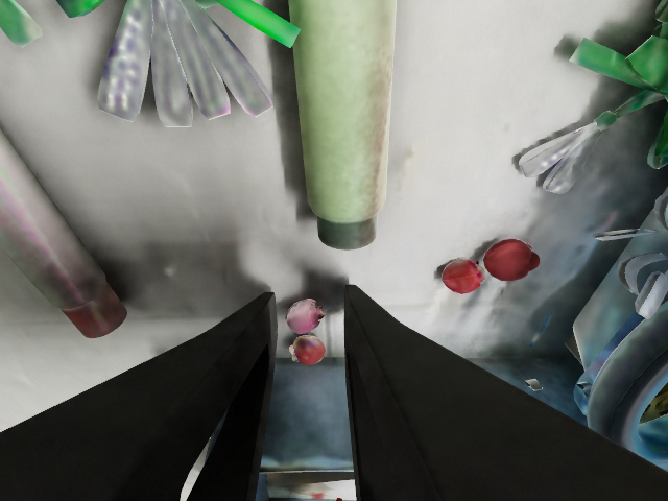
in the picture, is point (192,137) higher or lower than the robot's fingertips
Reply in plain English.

Point (192,137) is higher in the picture.

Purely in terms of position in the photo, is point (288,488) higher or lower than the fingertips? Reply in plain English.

Point (288,488) is lower in the photo.

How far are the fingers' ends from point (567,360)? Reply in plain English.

The gap from the gripper tips to point (567,360) is around 88 mm.

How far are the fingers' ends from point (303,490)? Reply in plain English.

The gap from the gripper tips to point (303,490) is around 135 mm.

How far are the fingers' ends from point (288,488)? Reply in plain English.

The gap from the gripper tips to point (288,488) is around 134 mm.

